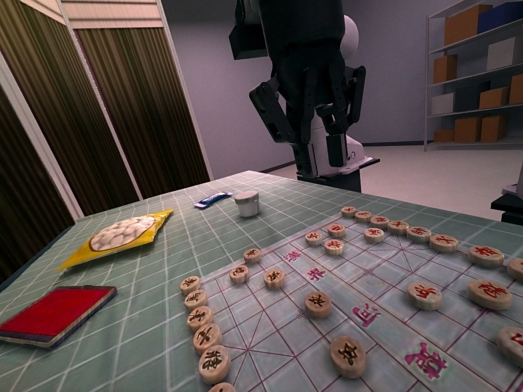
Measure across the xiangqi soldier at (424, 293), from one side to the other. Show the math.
Physical size ~ 2.5 cm
Edges: (424, 282), (424, 309)
Size in the image = 309 - 282 = 27 px
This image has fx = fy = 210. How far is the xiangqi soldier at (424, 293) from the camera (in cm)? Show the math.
Depth = focal length * physical size / size in the image = 210 * 2.5 / 27 = 19.4 cm
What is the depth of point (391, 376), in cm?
14.5
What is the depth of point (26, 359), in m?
0.231
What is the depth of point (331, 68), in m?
0.205
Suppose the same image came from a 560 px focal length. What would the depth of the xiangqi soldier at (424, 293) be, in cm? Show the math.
Depth = focal length * physical size / size in the image = 560 * 2.5 / 27 = 51.9 cm
